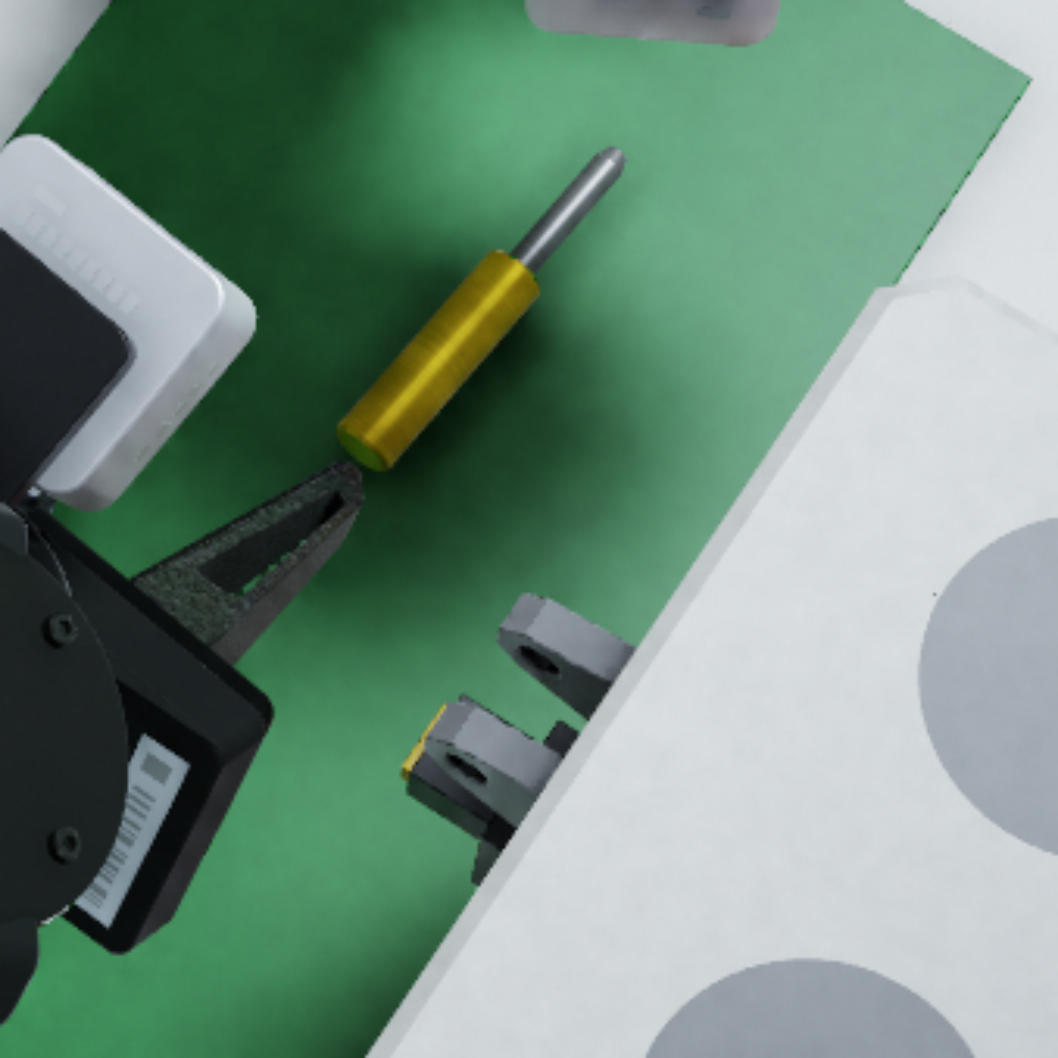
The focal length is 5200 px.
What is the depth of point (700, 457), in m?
0.933
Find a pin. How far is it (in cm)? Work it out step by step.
Pixel: (482, 291)
Edges: (356, 455), (620, 151)
Span in the image = sqrt((620 - 356)^2 + (455 - 151)^2) = 403 px
Physical span: about 7.6 cm
Depth = focal length * physical span / span in the image = 5200 * 7.6 / 403 = 98.1 cm
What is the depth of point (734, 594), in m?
0.718
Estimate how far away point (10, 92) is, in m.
0.961
